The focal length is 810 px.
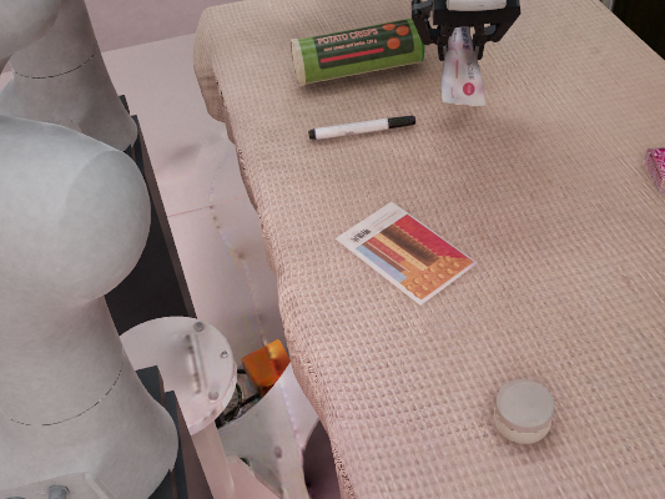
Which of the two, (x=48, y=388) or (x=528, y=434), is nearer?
(x=48, y=388)

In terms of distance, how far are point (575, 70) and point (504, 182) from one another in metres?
0.267

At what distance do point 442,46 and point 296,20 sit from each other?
1.184 ft

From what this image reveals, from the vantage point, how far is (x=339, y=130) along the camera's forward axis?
1092mm

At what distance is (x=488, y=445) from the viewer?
2.510ft

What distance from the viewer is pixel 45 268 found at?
460mm

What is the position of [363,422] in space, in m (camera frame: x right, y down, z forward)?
(0.030, 0.168, 0.791)

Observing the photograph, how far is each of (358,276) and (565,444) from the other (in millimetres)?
291

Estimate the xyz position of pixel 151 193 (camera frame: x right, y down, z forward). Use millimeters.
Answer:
(-251, -77, 1119)

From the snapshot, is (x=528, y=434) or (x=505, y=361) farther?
(x=505, y=361)

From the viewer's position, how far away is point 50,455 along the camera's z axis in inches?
25.58

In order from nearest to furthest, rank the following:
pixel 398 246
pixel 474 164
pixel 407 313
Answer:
pixel 407 313 → pixel 398 246 → pixel 474 164

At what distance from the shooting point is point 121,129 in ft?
3.507

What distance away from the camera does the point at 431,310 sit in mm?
883

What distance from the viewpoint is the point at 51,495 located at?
2.164 ft

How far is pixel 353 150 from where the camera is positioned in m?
1.082

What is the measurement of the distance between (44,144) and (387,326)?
1.590ft

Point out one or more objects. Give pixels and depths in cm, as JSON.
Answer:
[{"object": "white marker pen", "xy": [336, 130], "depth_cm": 109.2}, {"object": "round jar", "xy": [510, 434], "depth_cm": 75.7}, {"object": "toothpaste tube", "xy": [464, 84], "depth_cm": 103.1}, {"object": "green can", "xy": [332, 62], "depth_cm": 115.2}]
